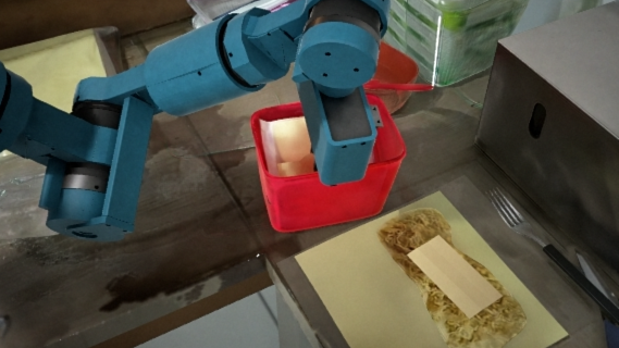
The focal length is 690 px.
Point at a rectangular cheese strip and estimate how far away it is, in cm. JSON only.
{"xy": [459, 286], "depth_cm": 75.7}
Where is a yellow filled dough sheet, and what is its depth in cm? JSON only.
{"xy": [385, 347], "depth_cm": 72.6}
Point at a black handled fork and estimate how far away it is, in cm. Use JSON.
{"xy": [581, 282], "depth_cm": 75.9}
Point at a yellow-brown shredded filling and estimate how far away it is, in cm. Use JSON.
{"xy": [503, 323], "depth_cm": 72.8}
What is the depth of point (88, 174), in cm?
63.1
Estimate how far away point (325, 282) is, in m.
0.785
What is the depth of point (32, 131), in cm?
59.2
